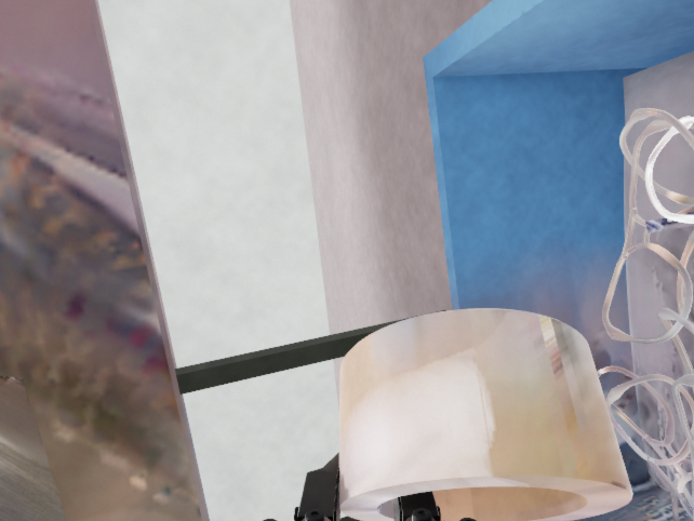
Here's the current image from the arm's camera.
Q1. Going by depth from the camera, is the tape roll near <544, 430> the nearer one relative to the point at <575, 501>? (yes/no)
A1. yes

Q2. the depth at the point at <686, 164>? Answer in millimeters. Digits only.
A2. 306

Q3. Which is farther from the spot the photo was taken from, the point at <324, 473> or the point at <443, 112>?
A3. point at <443, 112>

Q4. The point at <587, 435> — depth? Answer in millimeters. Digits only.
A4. 140

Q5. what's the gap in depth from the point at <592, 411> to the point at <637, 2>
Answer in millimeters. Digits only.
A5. 97

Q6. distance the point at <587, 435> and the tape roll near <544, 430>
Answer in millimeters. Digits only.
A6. 16

